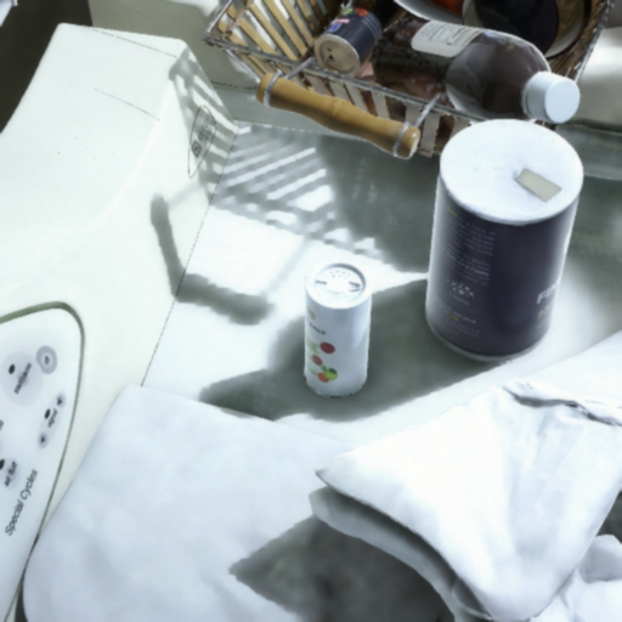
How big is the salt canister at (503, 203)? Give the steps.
Physical size ≈ 15.8 cm
Endpoints: (469, 358), (522, 120)
Apparent size = √((522 − 469)² + (358 − 120)²) = 244 px
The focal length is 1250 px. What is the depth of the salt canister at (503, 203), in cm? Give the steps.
Distance from the camera = focal length × physical size ÷ apparent size = 1250 × 15.8 ÷ 244 = 80.9 cm
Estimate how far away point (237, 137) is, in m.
0.953
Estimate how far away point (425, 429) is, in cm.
71.4
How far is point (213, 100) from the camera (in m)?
0.932
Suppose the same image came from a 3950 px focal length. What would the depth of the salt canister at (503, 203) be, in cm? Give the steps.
Distance from the camera = focal length × physical size ÷ apparent size = 3950 × 15.8 ÷ 244 = 255.8 cm
